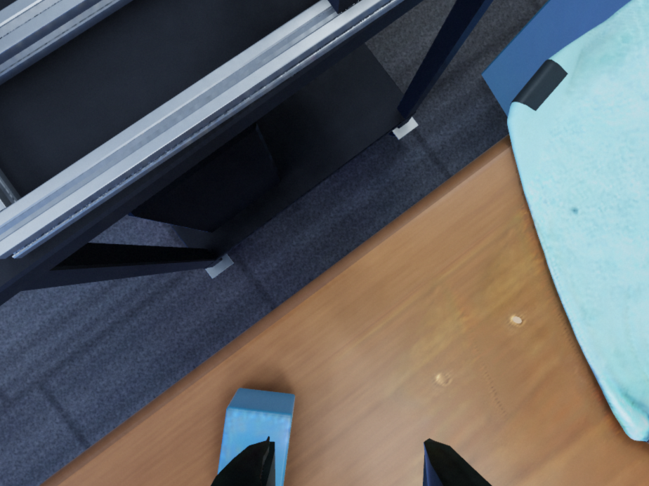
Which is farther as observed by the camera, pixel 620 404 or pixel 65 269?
pixel 65 269

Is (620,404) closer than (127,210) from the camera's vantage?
Yes

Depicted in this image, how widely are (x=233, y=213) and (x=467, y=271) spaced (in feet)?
1.879

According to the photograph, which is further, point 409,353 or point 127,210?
point 127,210

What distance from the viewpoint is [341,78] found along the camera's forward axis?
77.6 cm

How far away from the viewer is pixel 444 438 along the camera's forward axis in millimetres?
217

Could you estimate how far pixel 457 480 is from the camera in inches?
4.72

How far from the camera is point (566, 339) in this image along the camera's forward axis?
22.0 centimetres

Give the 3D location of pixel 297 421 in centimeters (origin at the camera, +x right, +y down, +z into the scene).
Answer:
(-1.4, 9.4, 21.5)

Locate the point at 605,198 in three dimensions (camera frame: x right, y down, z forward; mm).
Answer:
(155, -25, 220)

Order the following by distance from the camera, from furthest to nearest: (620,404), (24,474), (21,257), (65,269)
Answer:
(24,474)
(65,269)
(21,257)
(620,404)

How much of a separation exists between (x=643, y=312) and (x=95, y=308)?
38.08 inches

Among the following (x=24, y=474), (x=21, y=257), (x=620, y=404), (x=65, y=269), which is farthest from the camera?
(x=24, y=474)

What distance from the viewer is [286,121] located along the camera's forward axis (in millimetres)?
771

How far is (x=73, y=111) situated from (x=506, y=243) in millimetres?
264

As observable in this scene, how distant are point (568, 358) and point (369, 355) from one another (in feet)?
0.359

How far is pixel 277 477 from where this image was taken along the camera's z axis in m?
0.185

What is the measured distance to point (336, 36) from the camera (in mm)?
242

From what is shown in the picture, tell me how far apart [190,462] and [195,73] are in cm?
22.0

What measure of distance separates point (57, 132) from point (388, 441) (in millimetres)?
260

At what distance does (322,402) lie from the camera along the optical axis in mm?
216

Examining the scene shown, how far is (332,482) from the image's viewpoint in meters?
0.215

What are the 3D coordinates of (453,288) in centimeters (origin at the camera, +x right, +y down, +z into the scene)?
(7.0, 2.5, 21.9)
